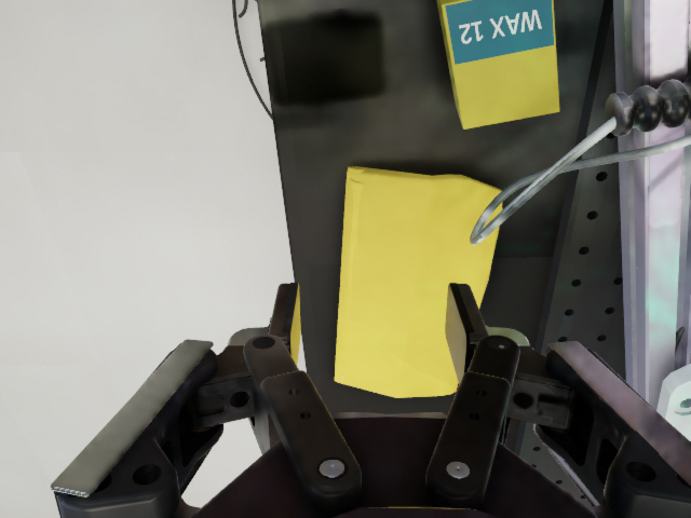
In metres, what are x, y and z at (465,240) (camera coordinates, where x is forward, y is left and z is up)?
(0.353, -0.069, 0.011)

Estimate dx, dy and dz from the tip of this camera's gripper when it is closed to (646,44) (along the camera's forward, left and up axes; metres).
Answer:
(0.017, -0.108, 0.101)

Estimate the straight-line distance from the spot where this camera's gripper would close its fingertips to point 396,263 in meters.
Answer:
0.140

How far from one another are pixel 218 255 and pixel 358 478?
48.15 inches

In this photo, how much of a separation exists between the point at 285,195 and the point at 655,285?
0.204 meters

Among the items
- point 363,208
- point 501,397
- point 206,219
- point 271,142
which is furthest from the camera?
point 206,219

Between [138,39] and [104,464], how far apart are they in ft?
3.350

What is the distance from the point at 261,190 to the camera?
47.64 inches

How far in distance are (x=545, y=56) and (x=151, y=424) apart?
0.729 ft

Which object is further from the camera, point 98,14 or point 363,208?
point 98,14

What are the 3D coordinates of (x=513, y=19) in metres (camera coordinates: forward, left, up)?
(0.259, -0.070, 0.100)

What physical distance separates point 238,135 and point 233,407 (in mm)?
1011

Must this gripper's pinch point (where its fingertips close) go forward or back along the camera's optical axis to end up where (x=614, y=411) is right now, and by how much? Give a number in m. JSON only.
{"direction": "back", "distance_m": 0.078}

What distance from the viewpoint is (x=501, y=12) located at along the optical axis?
25.7 cm

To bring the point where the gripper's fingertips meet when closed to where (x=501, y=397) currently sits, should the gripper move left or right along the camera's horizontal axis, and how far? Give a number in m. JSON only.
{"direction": "right", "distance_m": 0.027}

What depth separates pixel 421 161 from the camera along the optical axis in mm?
336

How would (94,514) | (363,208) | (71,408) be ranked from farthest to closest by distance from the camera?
(71,408) → (363,208) → (94,514)

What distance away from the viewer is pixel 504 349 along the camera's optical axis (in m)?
0.172

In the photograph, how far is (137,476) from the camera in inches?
5.16

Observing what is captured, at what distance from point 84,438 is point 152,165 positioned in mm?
964

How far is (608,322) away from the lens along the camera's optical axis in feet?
1.307

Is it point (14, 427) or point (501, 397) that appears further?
point (14, 427)

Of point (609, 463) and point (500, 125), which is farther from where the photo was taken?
point (500, 125)

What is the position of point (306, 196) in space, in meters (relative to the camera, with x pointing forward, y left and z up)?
(0.351, 0.022, 0.035)

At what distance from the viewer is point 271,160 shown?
116.7 cm

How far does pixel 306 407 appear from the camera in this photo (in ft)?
0.470

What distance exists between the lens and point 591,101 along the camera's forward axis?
30.3 centimetres
